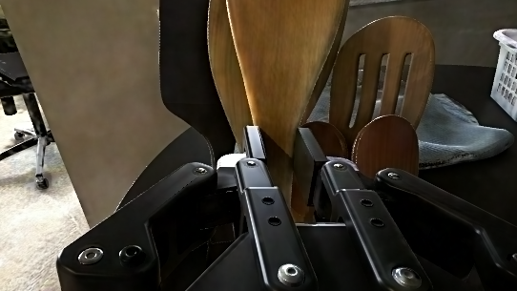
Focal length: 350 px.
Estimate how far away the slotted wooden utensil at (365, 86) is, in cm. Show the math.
Physical size ≈ 5.8 cm
Opposite edges: (331, 84), (430, 92)
Size in the image = sqrt((430 - 331)^2 + (92 - 84)^2) = 99 px
Depth = focal length * physical size / size in the image = 350 * 5.8 / 99 = 20.5 cm
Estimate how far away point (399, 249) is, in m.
0.083
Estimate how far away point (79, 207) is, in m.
1.587
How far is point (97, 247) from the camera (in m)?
0.084
